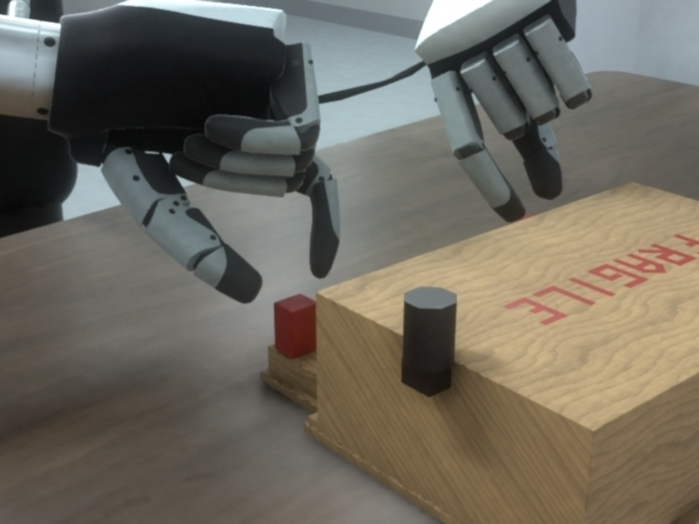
| the point at column 662, row 161 or the point at column 122, row 190 farther away | The point at column 662, row 161 |
| the point at column 240, row 121 or the point at column 526, row 457 nearer camera | The point at column 526, row 457 |
| depth at the point at column 541, row 42 | 23.0 in |
| the point at column 111, row 493 z-depth | 18.7 in |
| depth reading for the point at column 511, row 269 | 20.0 in |
| distance the point at column 111, row 493 to the point at column 122, row 190 | 5.8 in |
